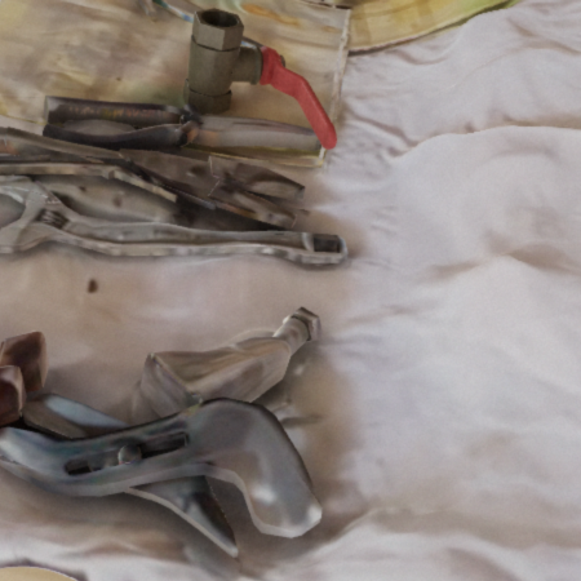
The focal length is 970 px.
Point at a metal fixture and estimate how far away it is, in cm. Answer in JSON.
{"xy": [160, 378], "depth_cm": 37.3}
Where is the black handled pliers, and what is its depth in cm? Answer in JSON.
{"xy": [248, 131], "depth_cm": 52.9}
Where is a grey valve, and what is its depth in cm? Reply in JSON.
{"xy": [216, 41], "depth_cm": 53.8}
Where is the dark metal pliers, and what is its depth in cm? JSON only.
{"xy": [196, 181], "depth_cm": 49.1}
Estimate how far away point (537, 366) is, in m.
0.38
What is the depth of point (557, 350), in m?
0.38
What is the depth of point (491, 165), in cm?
47.7
